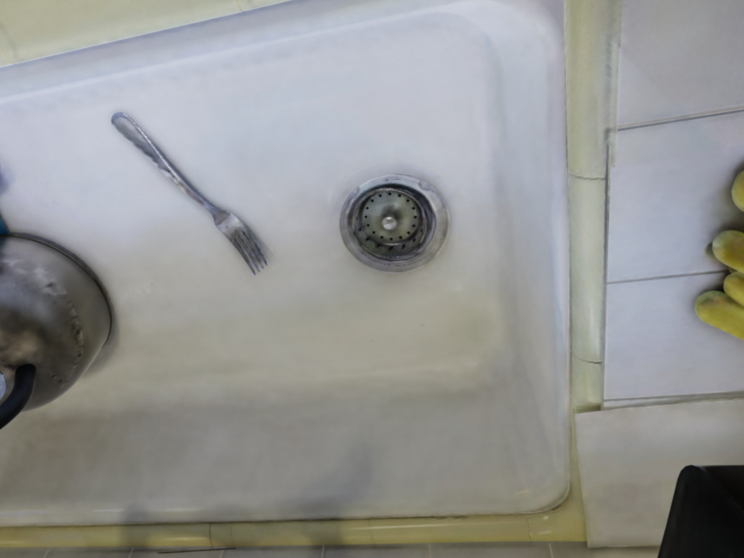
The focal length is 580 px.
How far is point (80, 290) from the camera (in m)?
0.648
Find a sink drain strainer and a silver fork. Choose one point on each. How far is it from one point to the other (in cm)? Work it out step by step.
Sink drain strainer: pixel (391, 212), depth ≈ 62.0 cm
Silver fork: pixel (233, 223), depth ≈ 62.4 cm
Gap in the image plane ≈ 16.9 cm
Depth gap = 62.4 - 62.0 = 0.4 cm
Total distance = √(gap in the image plane² + depth gap²) = √(16.9² + 0.4²) = 16.9 cm
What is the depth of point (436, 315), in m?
0.652
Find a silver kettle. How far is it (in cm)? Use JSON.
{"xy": [33, 303], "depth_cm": 59.5}
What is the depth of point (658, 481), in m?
0.487
